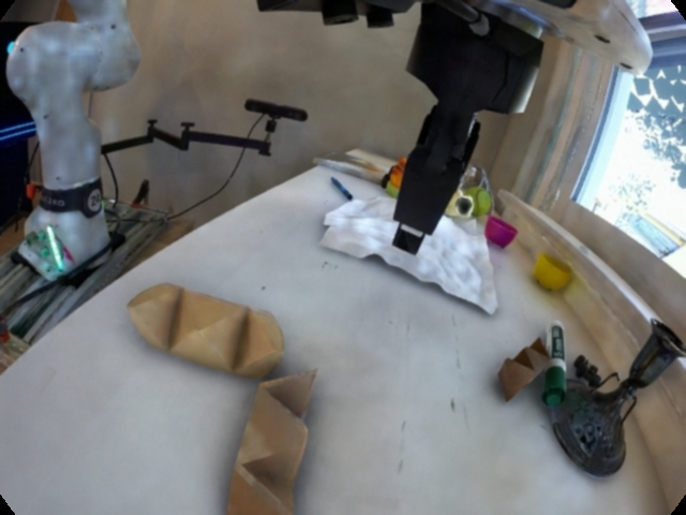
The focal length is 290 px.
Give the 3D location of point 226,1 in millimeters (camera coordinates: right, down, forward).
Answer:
(-478, -1051, 777)

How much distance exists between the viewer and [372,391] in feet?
0.44

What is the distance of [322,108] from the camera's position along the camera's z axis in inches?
36.54

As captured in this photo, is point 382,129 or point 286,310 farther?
point 382,129

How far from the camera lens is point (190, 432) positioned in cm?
8.7

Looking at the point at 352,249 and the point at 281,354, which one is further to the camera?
the point at 352,249

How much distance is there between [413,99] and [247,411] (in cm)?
100.2

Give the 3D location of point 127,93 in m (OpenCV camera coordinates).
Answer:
(-1.114, -0.843, 1.012)

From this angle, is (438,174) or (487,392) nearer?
(438,174)

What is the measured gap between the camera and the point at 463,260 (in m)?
0.31

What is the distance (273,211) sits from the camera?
28.7 cm

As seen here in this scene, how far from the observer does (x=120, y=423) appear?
0.250 feet

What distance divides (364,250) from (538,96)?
79.1 cm

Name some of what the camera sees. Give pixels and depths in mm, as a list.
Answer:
- magenta plastic cup [497, 235]: 412 mm
- dark metal candle holder [598, 447]: 100 mm
- brown angular strip [285, 436]: 82 mm
- glossy book [374, 176]: 526 mm

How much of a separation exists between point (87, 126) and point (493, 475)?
21.76 inches

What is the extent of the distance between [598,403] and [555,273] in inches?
9.39

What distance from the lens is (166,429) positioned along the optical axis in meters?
0.08

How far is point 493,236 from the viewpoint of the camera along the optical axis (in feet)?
1.38
